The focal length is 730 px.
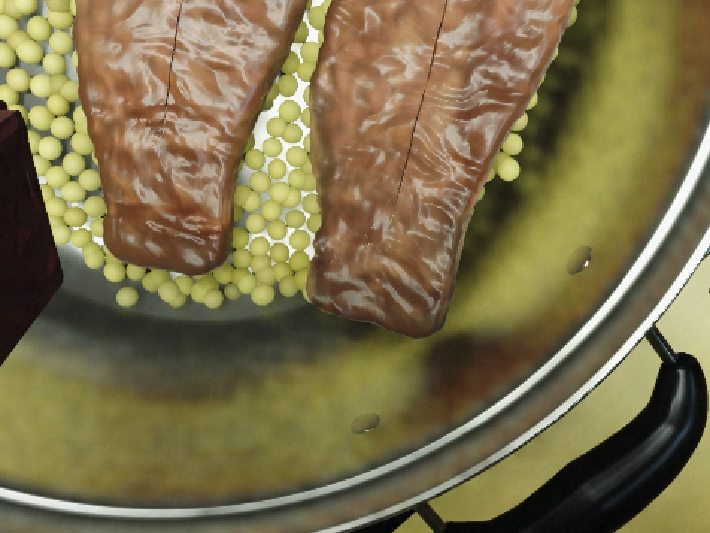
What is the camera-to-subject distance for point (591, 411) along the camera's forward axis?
0.31 metres

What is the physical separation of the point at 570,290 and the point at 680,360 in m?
0.03

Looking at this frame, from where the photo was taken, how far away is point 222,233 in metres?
0.21

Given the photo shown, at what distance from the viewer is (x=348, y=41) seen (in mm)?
208

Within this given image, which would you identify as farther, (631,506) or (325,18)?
(325,18)

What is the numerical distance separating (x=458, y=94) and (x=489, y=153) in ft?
0.06

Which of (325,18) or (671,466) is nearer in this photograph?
(671,466)

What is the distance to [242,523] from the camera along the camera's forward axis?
17.5cm

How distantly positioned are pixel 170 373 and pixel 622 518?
134mm

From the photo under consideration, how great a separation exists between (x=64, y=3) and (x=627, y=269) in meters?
0.17

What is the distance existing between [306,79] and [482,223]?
0.07 meters

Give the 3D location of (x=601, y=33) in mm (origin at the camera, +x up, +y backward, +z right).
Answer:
(66, -205, 70)

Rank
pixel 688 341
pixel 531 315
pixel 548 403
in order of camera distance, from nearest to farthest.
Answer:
pixel 548 403
pixel 531 315
pixel 688 341

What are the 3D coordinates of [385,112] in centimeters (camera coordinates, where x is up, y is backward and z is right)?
(4.3, -20.4, 0.9)

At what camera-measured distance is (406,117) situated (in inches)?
7.96

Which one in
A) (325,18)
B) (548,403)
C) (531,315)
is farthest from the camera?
(325,18)

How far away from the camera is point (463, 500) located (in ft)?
1.04

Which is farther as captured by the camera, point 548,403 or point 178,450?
point 178,450

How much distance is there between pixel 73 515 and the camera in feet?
0.57

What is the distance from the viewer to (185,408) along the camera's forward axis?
0.21 metres

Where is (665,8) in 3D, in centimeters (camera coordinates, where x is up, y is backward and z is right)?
(6.5, -18.4, 7.9)

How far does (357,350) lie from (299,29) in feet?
0.32

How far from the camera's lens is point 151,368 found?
0.732 ft
